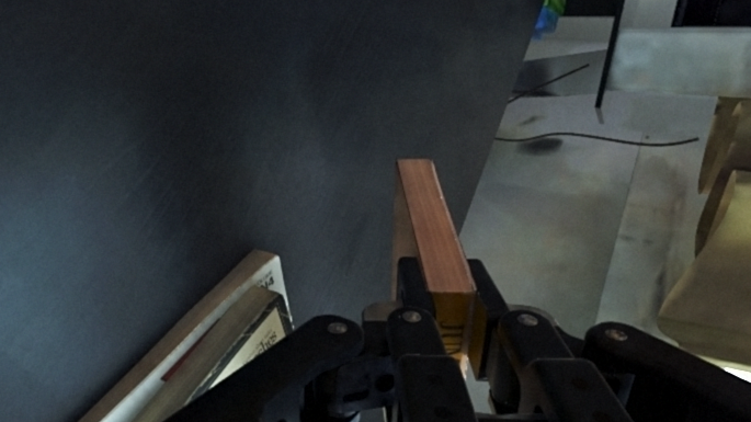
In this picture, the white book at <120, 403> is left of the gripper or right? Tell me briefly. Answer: Left.
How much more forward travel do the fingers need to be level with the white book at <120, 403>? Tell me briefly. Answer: 8 mm.
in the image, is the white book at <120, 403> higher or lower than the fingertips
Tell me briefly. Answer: The white book at <120, 403> is lower in the image.
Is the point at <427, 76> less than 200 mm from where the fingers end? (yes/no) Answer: No
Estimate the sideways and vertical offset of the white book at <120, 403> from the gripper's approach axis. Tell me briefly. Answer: Shift 118 mm left and 59 mm down.
